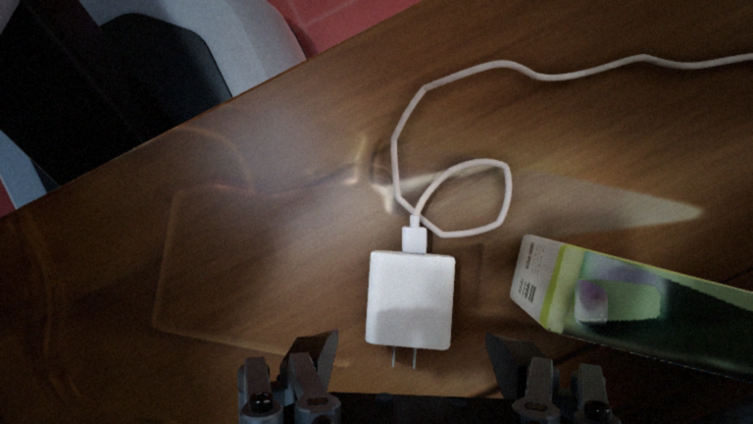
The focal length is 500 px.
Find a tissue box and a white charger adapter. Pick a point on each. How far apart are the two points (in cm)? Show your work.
Tissue box: pixel (583, 307), depth ≈ 23.2 cm
White charger adapter: pixel (399, 278), depth ≈ 29.0 cm
Gap across the image ≈ 8.3 cm
Depth gap = 29.0 - 23.2 = 5.8 cm
Total distance = √(gap across the image² + depth gap²) = √(8.3² + 5.8²) = 10.1 cm
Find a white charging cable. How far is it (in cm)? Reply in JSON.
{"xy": [677, 64], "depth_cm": 29.3}
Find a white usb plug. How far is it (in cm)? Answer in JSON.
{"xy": [411, 237], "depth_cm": 29.6}
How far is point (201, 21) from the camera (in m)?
0.725
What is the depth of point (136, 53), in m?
0.726
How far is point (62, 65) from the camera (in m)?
0.535
